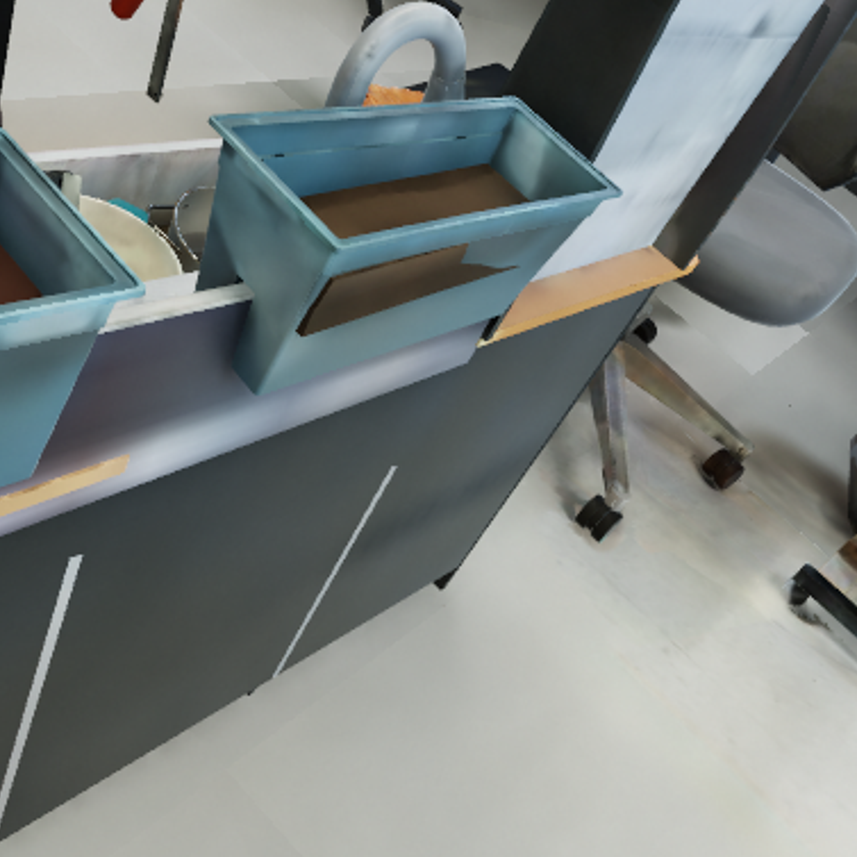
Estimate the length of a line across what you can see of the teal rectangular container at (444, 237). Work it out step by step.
Real size ≈ 14.0 cm
Edges: (400, 104), (414, 343)
Size in the image = √((414 - 400)² + (343 - 104)²) = 239 px
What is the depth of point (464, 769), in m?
1.21
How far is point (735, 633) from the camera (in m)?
1.59
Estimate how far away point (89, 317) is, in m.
0.38
